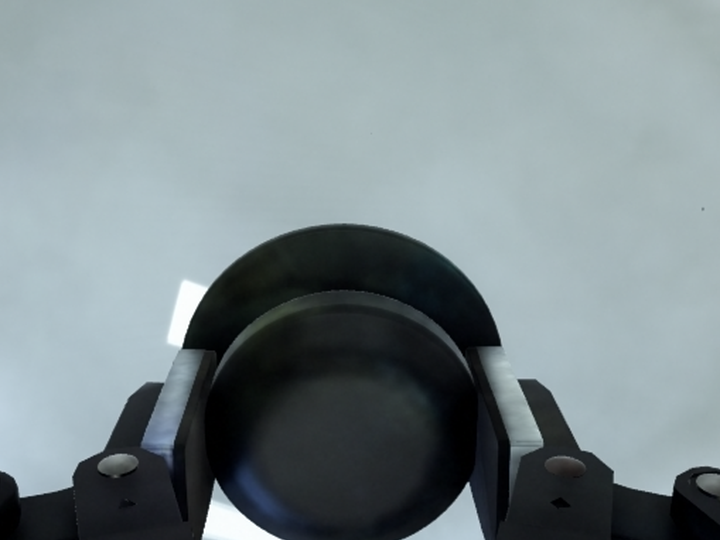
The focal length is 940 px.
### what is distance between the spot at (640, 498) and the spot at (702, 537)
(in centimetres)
1.3 centimetres

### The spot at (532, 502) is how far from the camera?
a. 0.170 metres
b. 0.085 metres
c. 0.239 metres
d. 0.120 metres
d

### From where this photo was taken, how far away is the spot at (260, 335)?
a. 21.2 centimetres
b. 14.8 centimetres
b

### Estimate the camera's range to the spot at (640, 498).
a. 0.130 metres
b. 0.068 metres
a

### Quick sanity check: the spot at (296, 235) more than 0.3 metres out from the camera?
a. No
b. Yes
a

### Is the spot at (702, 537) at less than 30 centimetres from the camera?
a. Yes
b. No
a

